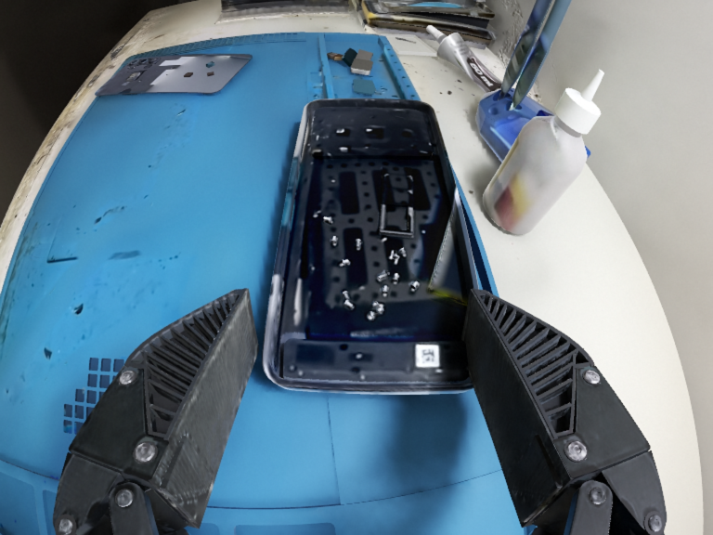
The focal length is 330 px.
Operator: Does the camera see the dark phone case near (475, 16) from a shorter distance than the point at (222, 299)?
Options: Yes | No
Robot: No
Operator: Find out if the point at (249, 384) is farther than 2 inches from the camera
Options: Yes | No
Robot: Yes
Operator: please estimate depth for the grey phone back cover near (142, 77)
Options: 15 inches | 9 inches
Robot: 9 inches
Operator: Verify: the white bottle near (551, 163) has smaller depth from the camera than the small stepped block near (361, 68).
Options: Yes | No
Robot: Yes
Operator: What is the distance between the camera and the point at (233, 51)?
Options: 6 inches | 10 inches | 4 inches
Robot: 10 inches
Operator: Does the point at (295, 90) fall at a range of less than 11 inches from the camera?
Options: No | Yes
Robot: Yes
